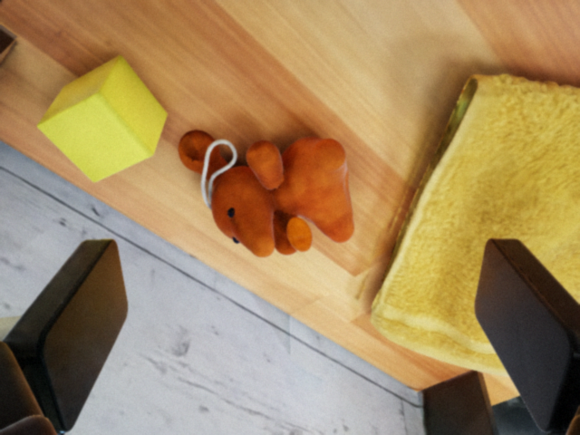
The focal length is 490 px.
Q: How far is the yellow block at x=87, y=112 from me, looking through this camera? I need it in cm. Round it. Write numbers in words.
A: seventeen centimetres
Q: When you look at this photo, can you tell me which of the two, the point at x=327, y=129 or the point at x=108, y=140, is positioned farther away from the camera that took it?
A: the point at x=327, y=129
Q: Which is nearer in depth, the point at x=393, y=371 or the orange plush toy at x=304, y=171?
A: the orange plush toy at x=304, y=171
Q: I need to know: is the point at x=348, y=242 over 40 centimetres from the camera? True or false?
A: false
